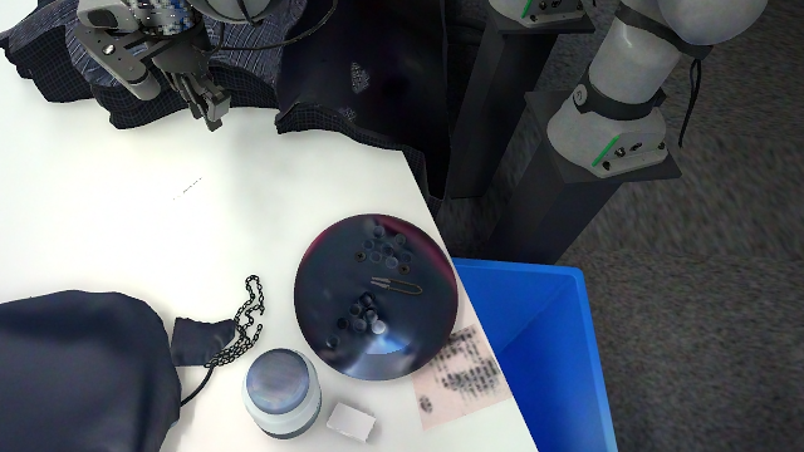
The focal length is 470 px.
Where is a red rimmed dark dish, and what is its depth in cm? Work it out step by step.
Position in the image: (317, 280)
Edges: (293, 296), (458, 296)
Apparent size = 458 − 293 = 165 px
Physical size ≈ 23.5 cm
Depth = focal length × physical size ÷ apparent size = 470 × 23.5 ÷ 165 = 66.9 cm
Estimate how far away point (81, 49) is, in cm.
70.0
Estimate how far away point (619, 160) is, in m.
0.858
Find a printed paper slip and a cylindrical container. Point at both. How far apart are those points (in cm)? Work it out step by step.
Printed paper slip: pixel (471, 386), depth ≈ 64.0 cm
Cylindrical container: pixel (280, 391), depth ≈ 49.6 cm
Difference across the image ≈ 22.5 cm
Depth difference = 64.0 − 49.6 = 14.4 cm
Distance = √(difference across the image² + depth difference²) = √(22.5² + 14.4²) = 26.7 cm
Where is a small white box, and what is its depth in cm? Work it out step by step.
Position in the image: (349, 427)
Edges: (331, 413), (370, 430)
Apparent size = √((370 − 331)² + (430 − 413)²) = 43 px
Physical size ≈ 5.2 cm
Depth = focal length × physical size ÷ apparent size = 470 × 5.2 ÷ 43 = 56.8 cm
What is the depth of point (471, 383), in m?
0.641
